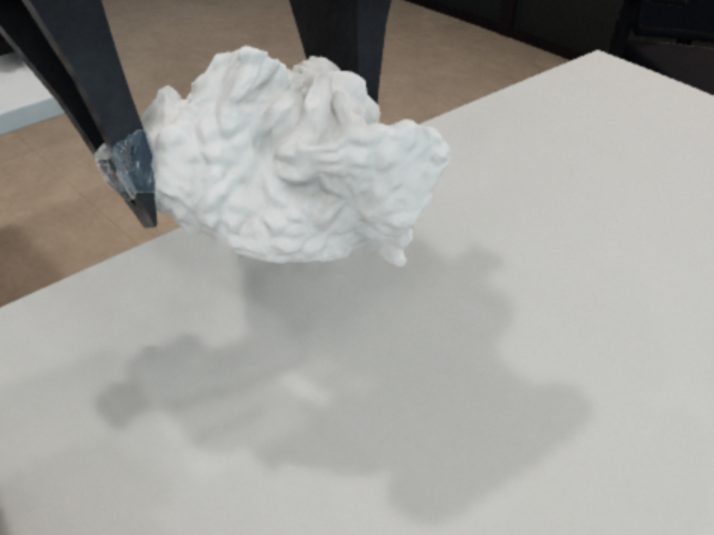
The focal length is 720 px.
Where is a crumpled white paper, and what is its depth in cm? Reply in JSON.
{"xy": [357, 178], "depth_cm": 15.4}
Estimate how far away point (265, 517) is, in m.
0.20
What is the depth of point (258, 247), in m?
0.16
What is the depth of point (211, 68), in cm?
15.4
